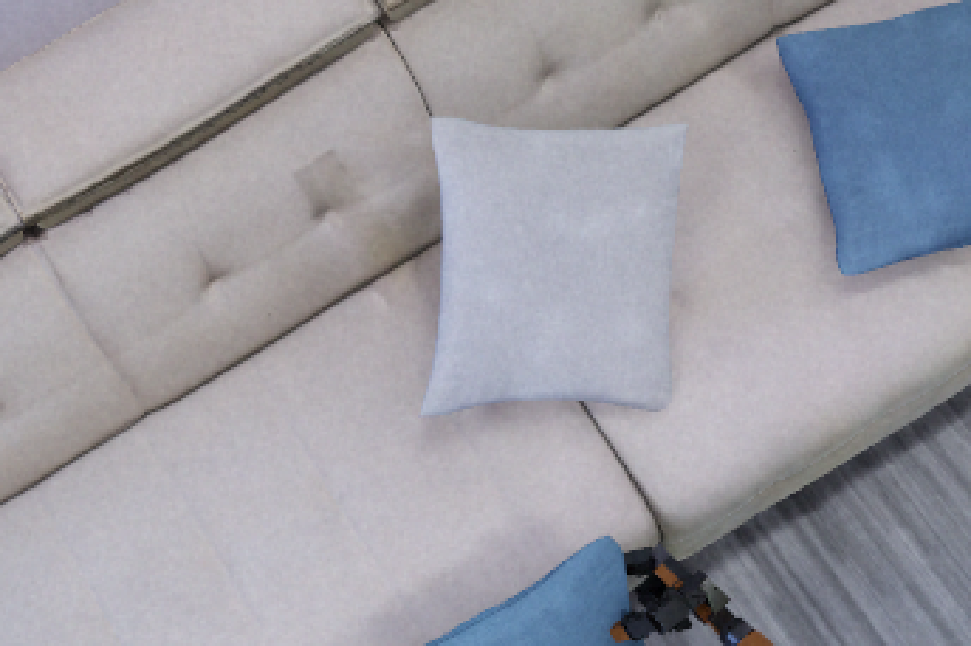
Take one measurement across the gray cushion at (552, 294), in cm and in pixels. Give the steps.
Actual size ≈ 39.5 cm
Endpoints: (547, 400), (560, 129)
Size in pixels = √((560 − 547)² + (400 − 129)²) = 271 px
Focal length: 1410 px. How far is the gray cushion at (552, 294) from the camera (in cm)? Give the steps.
Depth = focal length × actual size ÷ size in pixels = 1410 × 39.5 ÷ 271 = 205.5 cm
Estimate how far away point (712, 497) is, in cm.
220.6
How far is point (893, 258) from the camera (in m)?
2.14
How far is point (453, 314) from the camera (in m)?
2.05
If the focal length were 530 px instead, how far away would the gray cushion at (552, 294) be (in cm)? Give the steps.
Depth = focal length × actual size ÷ size in pixels = 530 × 39.5 ÷ 271 = 77.3 cm
